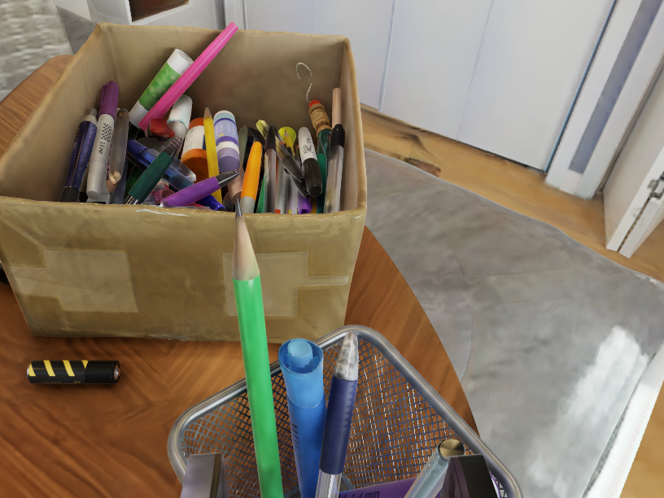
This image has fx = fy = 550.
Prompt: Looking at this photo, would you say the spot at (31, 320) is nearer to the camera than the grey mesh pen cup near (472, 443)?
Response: nope

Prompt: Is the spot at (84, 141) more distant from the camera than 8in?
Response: yep

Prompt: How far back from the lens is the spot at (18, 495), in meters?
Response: 0.267

